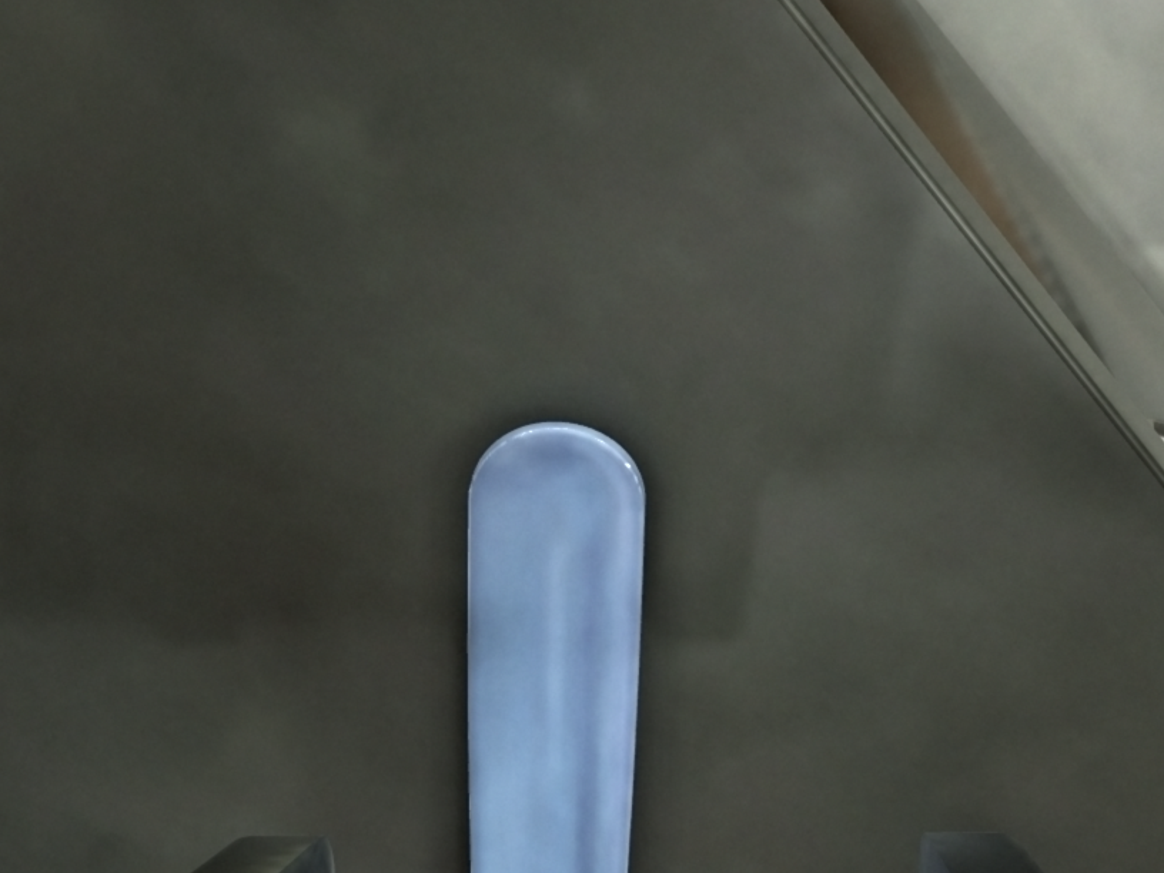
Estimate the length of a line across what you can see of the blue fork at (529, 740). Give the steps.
Actual span ≈ 1.6 cm
Opposite edges: (467, 740), (635, 740)
Span in pixels = 635 − 467 = 168 px
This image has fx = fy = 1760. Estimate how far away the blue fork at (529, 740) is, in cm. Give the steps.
Depth = focal length × actual span / span in pixels = 1760 × 1.6 / 168 = 16.8 cm
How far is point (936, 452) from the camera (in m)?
0.163
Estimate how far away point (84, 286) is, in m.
0.156
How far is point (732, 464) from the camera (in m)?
0.164
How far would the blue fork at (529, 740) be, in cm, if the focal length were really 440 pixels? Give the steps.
Depth = focal length × actual span / span in pixels = 440 × 1.6 / 168 = 4.2 cm
